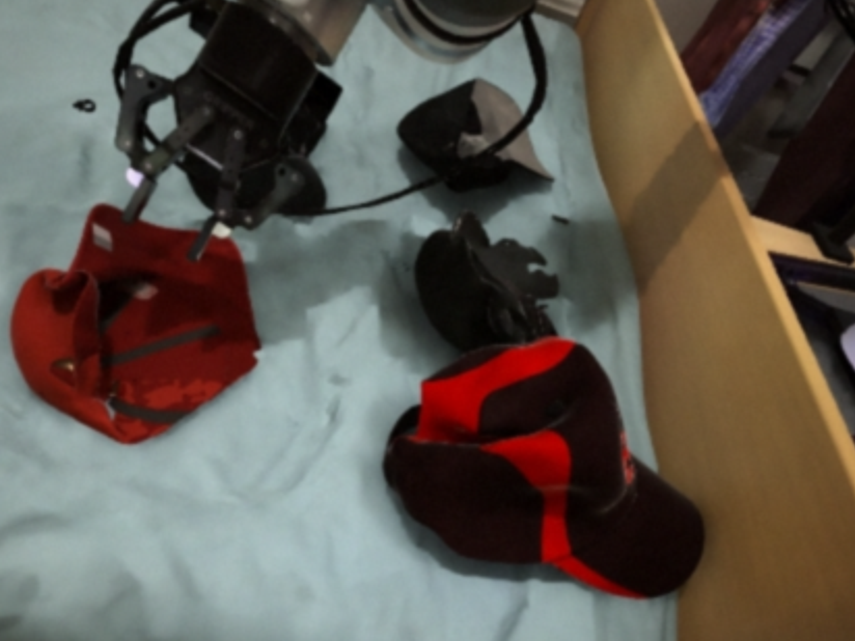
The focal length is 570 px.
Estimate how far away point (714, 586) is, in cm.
46.1
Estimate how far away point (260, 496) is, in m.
0.43
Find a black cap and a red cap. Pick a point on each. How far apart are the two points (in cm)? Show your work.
Black cap: pixel (499, 301), depth ≈ 52.2 cm
Red cap: pixel (167, 328), depth ≈ 50.9 cm
Gap in the image plane ≈ 30.2 cm
Depth gap = 52.2 − 50.9 = 1.3 cm
Straight-line distance = √(gap in the image plane² + depth gap²) = √(30.2² + 1.3²) = 30.2 cm
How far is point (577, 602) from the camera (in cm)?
44.0
